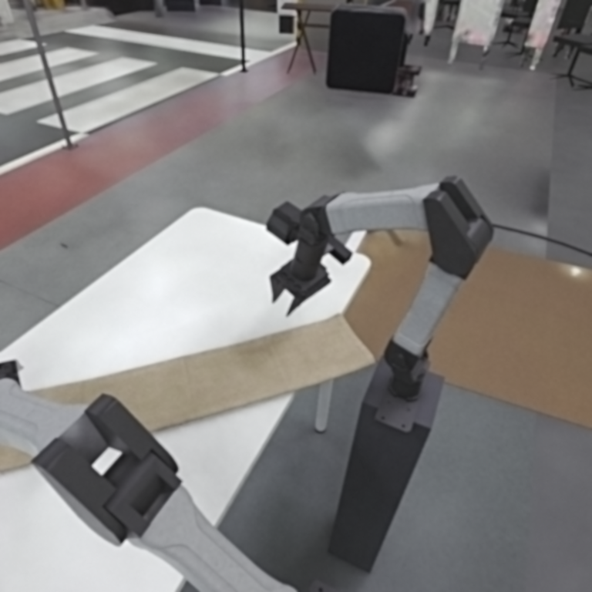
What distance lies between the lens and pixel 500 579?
53.85 inches

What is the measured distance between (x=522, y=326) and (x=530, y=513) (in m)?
0.972

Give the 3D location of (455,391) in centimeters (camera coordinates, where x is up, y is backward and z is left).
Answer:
(-40.8, -190.6, -68.0)

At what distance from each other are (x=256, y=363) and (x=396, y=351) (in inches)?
11.63

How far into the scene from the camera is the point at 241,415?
85.8cm

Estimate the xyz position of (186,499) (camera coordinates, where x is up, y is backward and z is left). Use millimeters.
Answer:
(-217, -480, 117)

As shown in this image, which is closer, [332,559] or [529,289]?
[332,559]

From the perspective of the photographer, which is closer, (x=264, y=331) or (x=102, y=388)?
(x=102, y=388)

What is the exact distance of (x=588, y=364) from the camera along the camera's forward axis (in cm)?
204.4

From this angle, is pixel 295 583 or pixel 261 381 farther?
pixel 295 583

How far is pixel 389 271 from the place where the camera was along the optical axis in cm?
253.2

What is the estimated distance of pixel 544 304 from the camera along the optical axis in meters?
2.357

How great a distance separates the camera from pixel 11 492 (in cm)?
72.8

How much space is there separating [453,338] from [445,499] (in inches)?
31.82

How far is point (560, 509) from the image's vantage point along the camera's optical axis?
1537 millimetres

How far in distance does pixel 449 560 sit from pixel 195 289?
115.2 cm

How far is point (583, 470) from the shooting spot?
165.1cm
